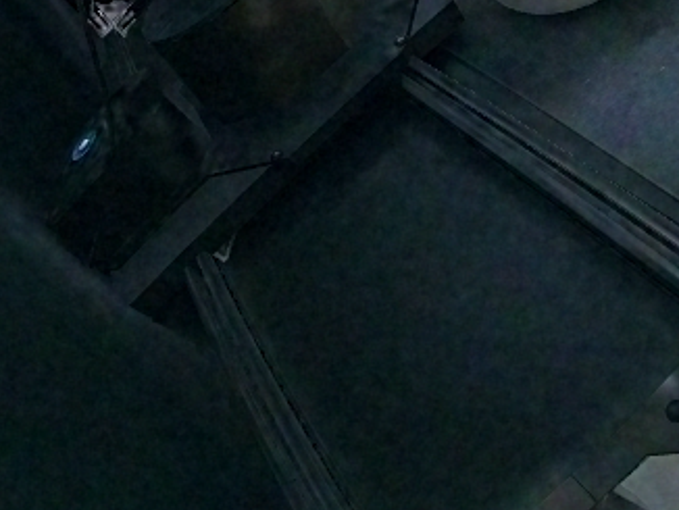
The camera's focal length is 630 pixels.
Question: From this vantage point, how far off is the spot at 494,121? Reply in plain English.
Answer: Around 282 mm.

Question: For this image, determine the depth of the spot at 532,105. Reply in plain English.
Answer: About 299 mm from the camera.

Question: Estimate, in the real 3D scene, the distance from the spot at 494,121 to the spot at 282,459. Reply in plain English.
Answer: 181 mm or so.

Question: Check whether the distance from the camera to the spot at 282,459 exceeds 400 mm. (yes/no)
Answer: no

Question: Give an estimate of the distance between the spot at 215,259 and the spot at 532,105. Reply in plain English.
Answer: About 202 mm apart.

